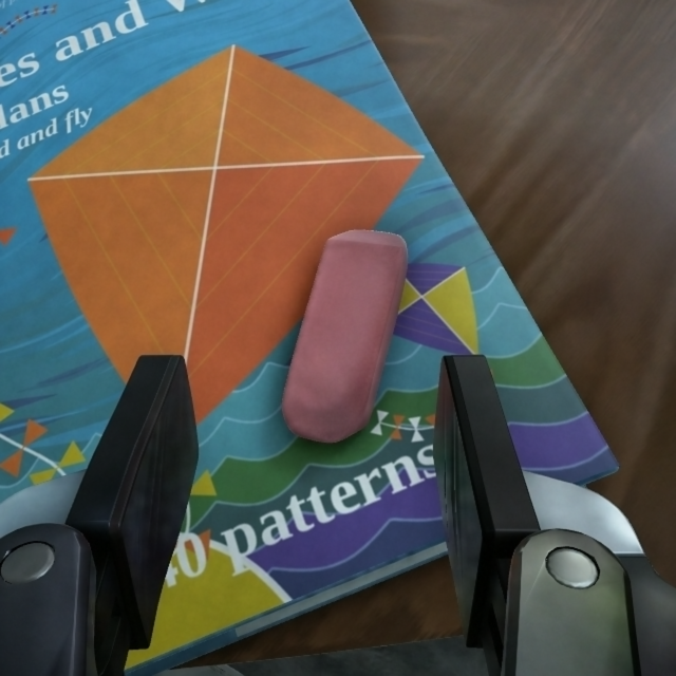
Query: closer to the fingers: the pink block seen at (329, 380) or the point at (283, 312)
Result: The pink block seen at (329, 380).
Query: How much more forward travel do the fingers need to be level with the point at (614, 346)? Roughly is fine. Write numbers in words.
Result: Seven centimetres.
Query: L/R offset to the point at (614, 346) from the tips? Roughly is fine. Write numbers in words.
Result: Right: eight centimetres.
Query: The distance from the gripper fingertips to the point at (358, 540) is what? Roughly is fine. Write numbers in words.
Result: Five centimetres.
